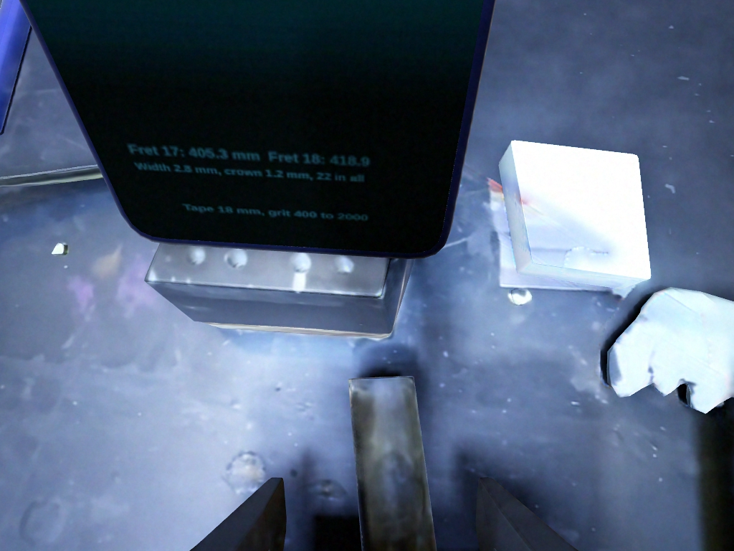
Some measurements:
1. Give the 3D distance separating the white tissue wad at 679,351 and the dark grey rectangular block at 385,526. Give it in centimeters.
10.5
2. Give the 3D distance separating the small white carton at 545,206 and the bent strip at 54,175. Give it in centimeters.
16.7
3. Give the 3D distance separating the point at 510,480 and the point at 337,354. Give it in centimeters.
7.0
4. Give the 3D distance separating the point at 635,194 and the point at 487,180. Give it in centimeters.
4.9
